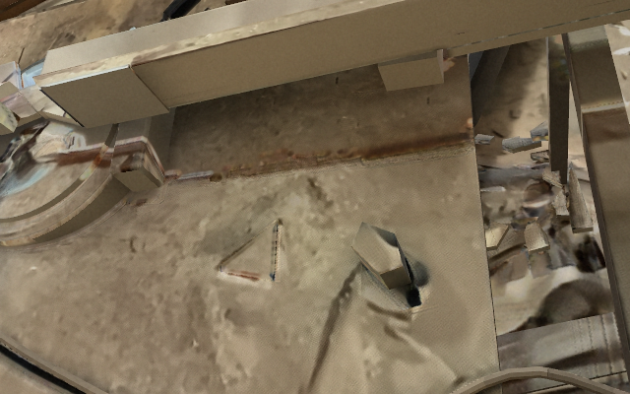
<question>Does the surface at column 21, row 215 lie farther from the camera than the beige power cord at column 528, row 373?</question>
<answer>yes</answer>
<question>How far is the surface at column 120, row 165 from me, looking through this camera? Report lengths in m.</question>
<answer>0.774m</answer>
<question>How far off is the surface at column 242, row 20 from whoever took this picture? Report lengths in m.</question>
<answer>0.792m</answer>
